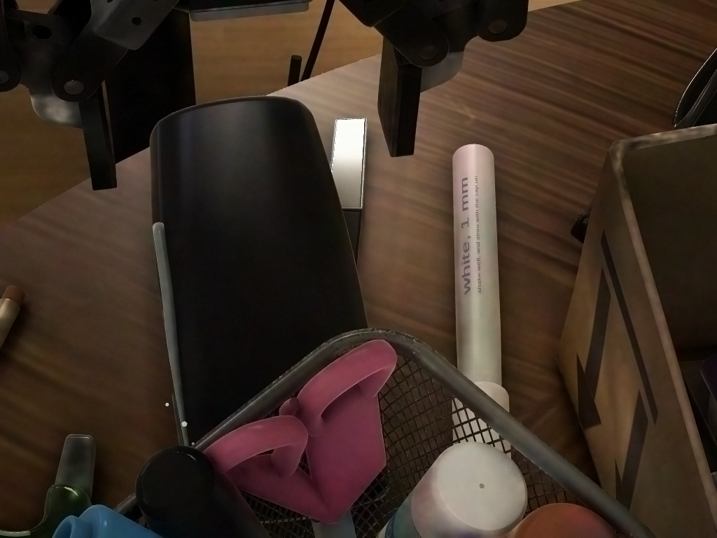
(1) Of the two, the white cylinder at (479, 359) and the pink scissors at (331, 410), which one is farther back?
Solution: the white cylinder
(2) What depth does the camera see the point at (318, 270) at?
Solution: roughly 17.2 inches
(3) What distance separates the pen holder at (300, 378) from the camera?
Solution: roughly 12.6 inches
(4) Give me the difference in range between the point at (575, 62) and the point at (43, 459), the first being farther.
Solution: roughly 4.7 inches
